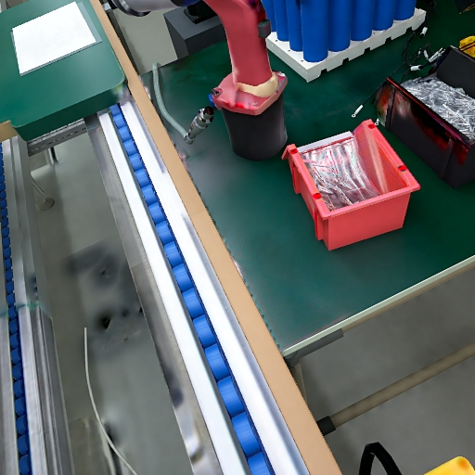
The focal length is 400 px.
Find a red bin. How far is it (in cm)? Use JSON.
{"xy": [390, 202], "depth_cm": 42.4}
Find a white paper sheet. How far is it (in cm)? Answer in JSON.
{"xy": [58, 39], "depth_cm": 80.5}
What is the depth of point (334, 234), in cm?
44.5
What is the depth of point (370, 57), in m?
0.66
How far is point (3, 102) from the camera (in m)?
0.71
